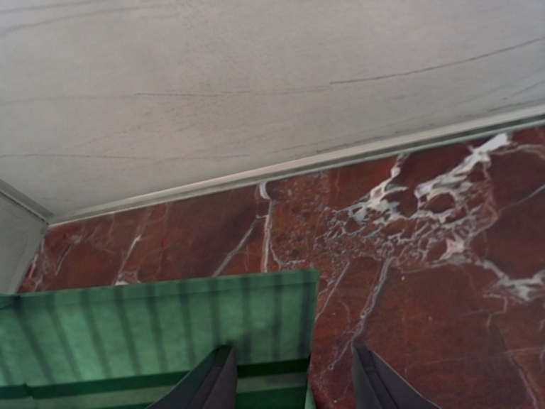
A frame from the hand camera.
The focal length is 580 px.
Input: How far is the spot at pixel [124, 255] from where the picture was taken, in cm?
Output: ~71 centimeters
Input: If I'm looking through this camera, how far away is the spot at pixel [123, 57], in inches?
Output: ~23 inches
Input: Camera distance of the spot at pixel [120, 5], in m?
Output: ~0.53 meters
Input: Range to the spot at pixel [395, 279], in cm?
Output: ~48 centimeters
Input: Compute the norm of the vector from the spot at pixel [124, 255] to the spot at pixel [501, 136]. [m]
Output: ~0.45 meters
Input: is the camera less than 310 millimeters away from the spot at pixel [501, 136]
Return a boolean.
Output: False
